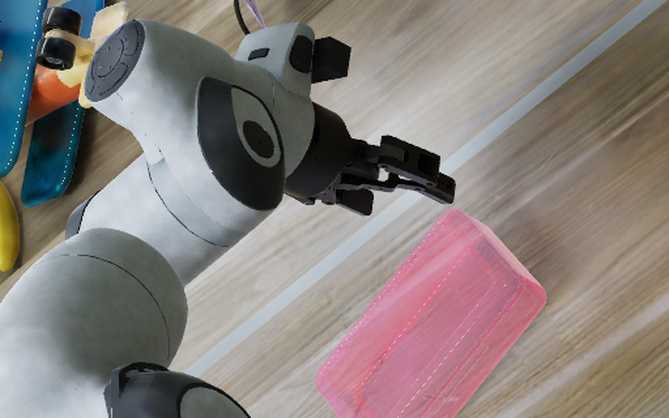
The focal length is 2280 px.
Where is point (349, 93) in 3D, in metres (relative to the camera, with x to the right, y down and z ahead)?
(0.014, -0.111, 2.179)

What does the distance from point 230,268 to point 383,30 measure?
0.900 feet

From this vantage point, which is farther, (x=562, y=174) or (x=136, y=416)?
(x=562, y=174)

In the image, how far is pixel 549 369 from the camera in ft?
6.243

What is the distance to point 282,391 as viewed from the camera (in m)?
2.108

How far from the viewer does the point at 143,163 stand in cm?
166.7

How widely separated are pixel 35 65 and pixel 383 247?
0.556 meters

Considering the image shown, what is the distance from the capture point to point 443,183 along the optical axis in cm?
185.4

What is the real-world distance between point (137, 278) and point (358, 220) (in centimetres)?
70.4

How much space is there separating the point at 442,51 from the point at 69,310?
81.1cm

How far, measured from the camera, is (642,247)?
187.8cm

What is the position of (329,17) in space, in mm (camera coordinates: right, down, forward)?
(-4, -188, 2233)

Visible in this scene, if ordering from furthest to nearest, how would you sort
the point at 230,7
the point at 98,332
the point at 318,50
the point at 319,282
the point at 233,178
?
the point at 230,7 > the point at 319,282 > the point at 318,50 > the point at 233,178 > the point at 98,332

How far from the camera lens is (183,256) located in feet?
5.462

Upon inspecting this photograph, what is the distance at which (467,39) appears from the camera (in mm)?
2095

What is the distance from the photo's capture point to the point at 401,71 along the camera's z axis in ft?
7.020

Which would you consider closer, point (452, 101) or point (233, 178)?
point (233, 178)
